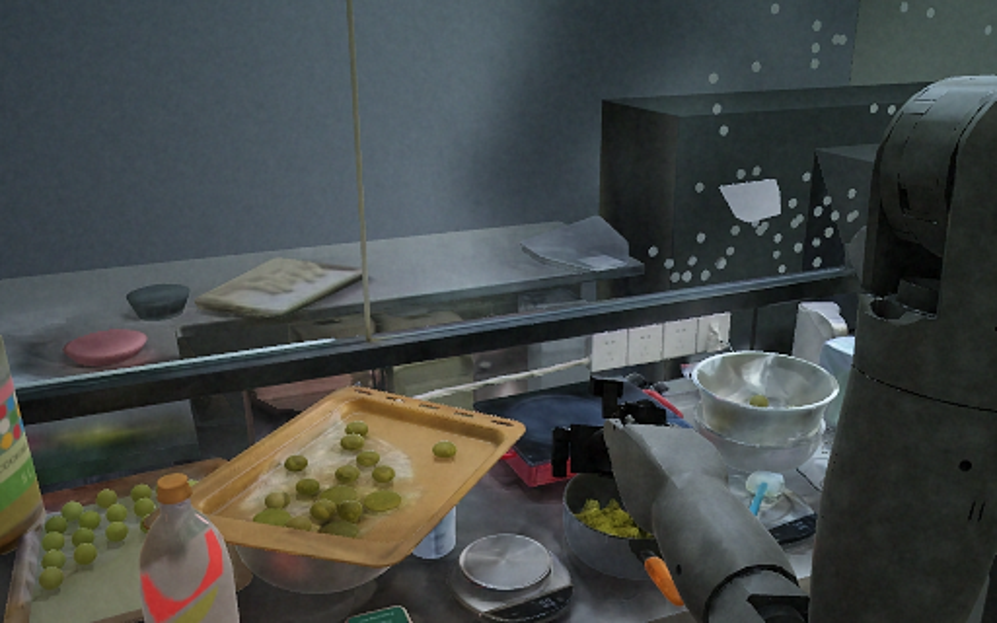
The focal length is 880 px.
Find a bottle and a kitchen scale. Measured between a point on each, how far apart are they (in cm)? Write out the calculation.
Bottle: pixel (199, 573), depth ≈ 103.2 cm
Kitchen scale: pixel (534, 577), depth ≈ 127.6 cm
Offset across the image ≈ 40.8 cm
Depth offset = 127.6 − 103.2 = 24.4 cm
Distance = √(offset across the image² + depth offset²) = √(40.8² + 24.4²) = 47.5 cm
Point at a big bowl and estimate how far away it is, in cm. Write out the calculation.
Location: (816, 388)
Opposite edges: (701, 399), (832, 399)
Apparent span = 832 − 701 = 131 px
Physical span ≈ 22.3 cm
Depth = focal length × physical span / apparent span = 880 × 22.3 / 131 = 149.8 cm
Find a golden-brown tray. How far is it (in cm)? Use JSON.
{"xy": [314, 429], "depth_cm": 144.2}
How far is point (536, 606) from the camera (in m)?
1.240
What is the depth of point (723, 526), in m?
0.825
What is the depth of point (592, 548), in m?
1.313
